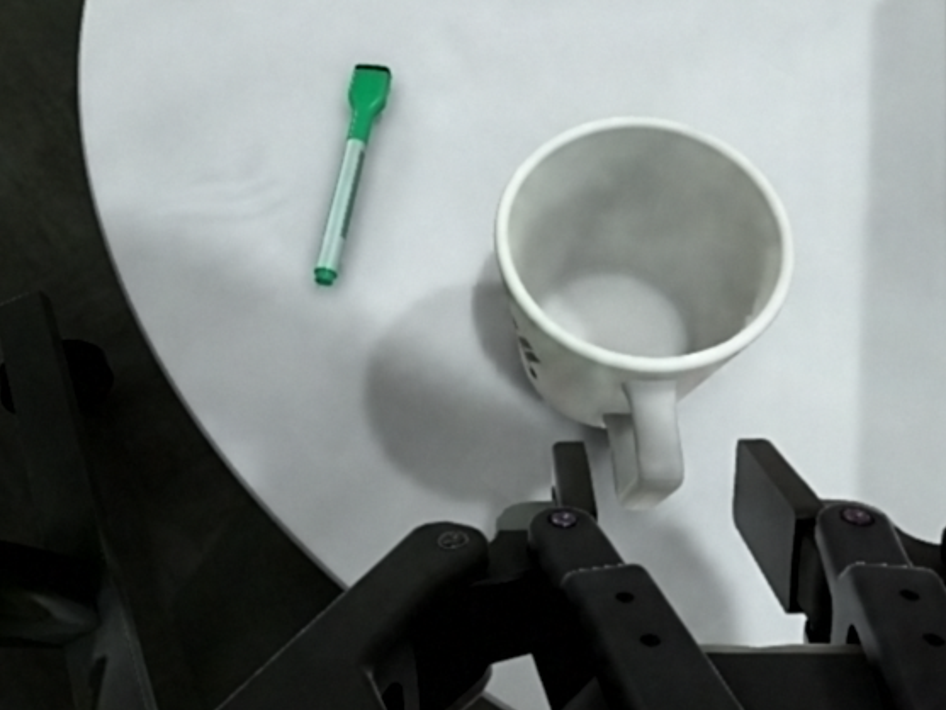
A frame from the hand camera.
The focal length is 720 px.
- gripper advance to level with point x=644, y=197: 12.5 cm
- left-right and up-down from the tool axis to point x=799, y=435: 8.2 cm to the right; 3.6 cm down
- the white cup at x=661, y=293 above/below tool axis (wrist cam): 1.8 cm up
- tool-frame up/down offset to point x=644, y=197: 5.9 cm up
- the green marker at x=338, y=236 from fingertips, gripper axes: 11.4 cm to the left; 4.0 cm up; 16.5 cm forward
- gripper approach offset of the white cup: 15.2 cm
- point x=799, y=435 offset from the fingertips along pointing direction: 12.3 cm
